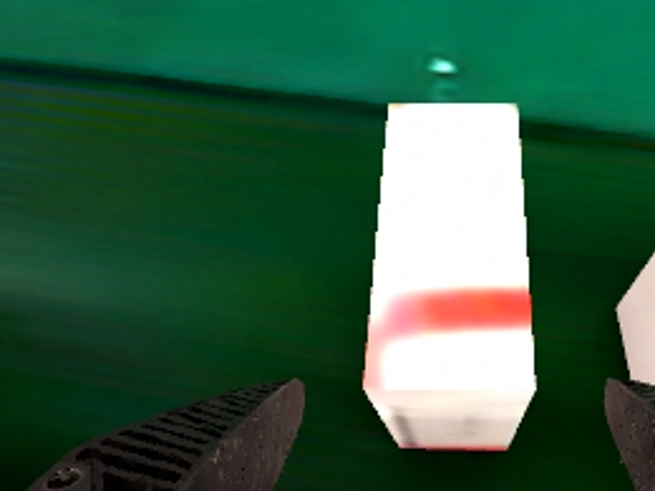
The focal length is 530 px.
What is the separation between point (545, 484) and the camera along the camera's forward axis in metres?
0.27

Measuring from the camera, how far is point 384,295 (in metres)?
0.20

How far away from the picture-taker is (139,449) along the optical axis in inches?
4.27

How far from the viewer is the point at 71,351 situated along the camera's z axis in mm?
382

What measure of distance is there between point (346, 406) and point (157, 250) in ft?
0.58

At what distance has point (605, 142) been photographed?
371 mm

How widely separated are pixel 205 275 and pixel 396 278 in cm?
20.8

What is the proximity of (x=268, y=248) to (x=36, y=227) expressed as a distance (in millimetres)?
168

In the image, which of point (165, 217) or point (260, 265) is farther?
point (165, 217)

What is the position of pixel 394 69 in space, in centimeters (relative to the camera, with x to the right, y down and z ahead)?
(6.1, -14.6, 44.1)

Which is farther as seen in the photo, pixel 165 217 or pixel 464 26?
pixel 464 26

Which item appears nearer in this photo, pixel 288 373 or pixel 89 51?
pixel 288 373

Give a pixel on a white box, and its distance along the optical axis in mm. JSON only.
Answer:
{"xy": [434, 346], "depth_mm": 191}

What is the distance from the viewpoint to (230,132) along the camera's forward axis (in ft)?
1.48

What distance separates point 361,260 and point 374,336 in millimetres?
171

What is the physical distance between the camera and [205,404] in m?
0.13

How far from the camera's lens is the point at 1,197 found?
46.2 centimetres

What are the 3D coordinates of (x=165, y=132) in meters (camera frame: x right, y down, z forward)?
(-0.117, -0.089, 0.465)
